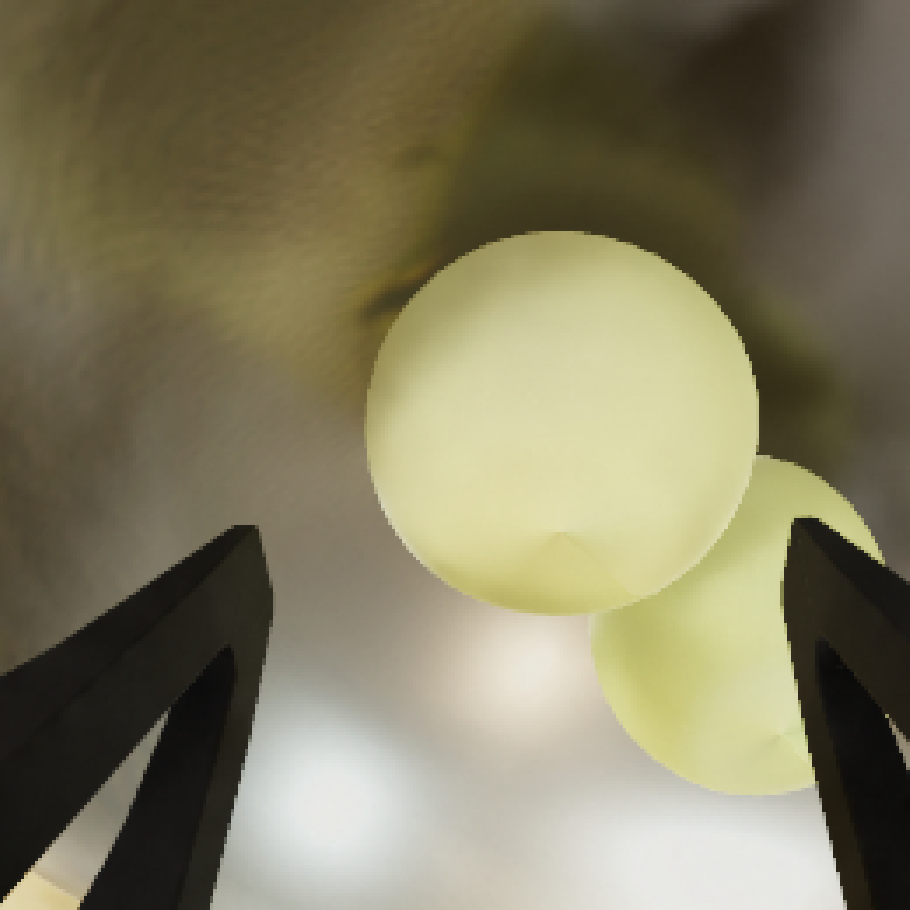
### Let me know whether the peeled onion at x=579, y=432 exceeds 0.09 m in width. Write 1 for yes and 0 for no.
0

